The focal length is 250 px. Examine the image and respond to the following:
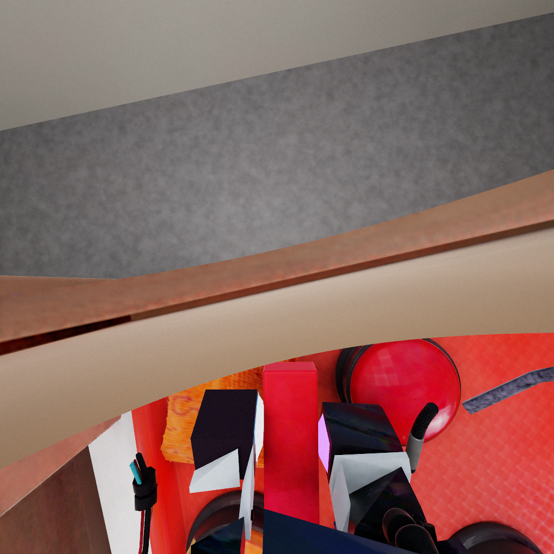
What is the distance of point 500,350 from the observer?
7.55 inches

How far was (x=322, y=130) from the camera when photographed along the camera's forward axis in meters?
0.96

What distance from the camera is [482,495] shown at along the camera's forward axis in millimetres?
190

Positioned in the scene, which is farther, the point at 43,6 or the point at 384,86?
the point at 384,86

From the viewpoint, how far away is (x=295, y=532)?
1.56 inches

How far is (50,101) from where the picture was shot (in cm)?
88.5

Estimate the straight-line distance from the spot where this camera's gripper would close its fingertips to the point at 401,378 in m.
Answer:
0.08

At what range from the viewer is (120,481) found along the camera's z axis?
0.664 feet

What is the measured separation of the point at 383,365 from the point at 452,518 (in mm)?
143

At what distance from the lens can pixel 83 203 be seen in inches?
37.45

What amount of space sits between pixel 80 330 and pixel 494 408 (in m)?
0.31

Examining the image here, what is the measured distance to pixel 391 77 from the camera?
3.189 ft

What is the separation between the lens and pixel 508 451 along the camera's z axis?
7.48 inches

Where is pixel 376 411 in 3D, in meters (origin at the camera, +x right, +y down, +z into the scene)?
(0.045, 0.061, 0.115)

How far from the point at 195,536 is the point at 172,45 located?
3.667 ft

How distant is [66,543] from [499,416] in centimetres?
33.9

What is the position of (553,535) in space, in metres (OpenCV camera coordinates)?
(0.205, 0.192, 0.188)

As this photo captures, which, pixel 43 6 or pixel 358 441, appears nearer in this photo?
pixel 358 441

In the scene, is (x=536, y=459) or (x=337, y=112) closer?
(x=536, y=459)

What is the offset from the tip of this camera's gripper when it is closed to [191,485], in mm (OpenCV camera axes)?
(-38, 13, -32)

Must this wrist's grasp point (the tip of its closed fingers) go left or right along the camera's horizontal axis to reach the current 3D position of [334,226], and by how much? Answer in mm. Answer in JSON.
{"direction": "right", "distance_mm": 208}

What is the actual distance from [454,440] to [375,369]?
0.10 metres

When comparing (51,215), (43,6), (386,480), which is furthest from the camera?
(51,215)

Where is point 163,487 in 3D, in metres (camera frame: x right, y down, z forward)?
(-0.081, 0.150, 0.181)

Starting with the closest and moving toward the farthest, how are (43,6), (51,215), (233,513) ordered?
(233,513), (43,6), (51,215)

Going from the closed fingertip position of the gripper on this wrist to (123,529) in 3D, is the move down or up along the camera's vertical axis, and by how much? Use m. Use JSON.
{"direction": "down", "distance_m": 0.136}

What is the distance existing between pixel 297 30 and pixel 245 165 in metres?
0.45
